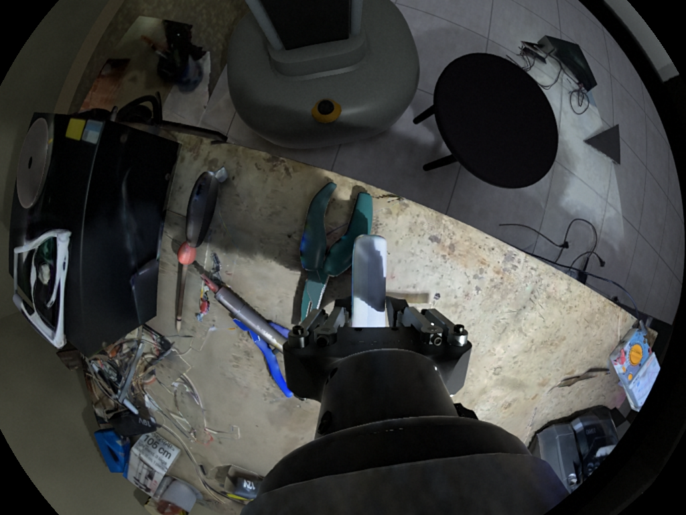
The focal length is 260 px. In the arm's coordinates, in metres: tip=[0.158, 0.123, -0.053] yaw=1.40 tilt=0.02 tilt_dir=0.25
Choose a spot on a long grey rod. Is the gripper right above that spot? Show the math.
Long grey rod: pixel (226, 302)
Where the gripper would land: (366, 287)
Gap right in the picture ≈ -0.140 m
Gap up in the picture ≈ -0.010 m
Picture right, in the arm's axes = (cos(yaw), sin(yaw)) = (cos(1.40), sin(1.40)) = (0.170, 0.985)
Picture up, in the arm's axes = (-sin(yaw), cos(yaw)) = (-0.985, 0.170)
Move = gap right × picture right + gap up × picture up = -0.140 × (0.170, 0.985) + (-0.010) × (-0.985, 0.170) = (-0.014, -0.140) m
New position = tip + move = (0.158, 0.123) + (-0.014, -0.140) = (0.144, -0.017) m
Distance to move = √((-0.014)² + (-0.140)²) = 0.141 m
Lined up (within 0.02 m)? 0.141 ≥ 0.02, so no
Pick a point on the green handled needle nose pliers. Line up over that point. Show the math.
Green handled needle nose pliers: pixel (363, 215)
Where the gripper would land: (366, 287)
Gap right in the picture ≈ -0.004 m
Gap up in the picture ≈ 0.074 m
Picture right, in the arm's axes = (cos(yaw), sin(yaw)) = (cos(1.40), sin(1.40)) = (0.170, 0.985)
Picture up, in the arm's axes = (-sin(yaw), cos(yaw)) = (-0.985, 0.170)
Move = gap right × picture right + gap up × picture up = -0.004 × (0.170, 0.985) + 0.074 × (-0.985, 0.170) = (-0.074, 0.009) m
New position = tip + move = (0.158, 0.123) + (-0.074, 0.009) = (0.084, 0.132) m
Distance to move = √((-0.074)² + 0.009²) = 0.075 m
Lined up already (within 0.02 m)? 0.075 ≥ 0.02, so no
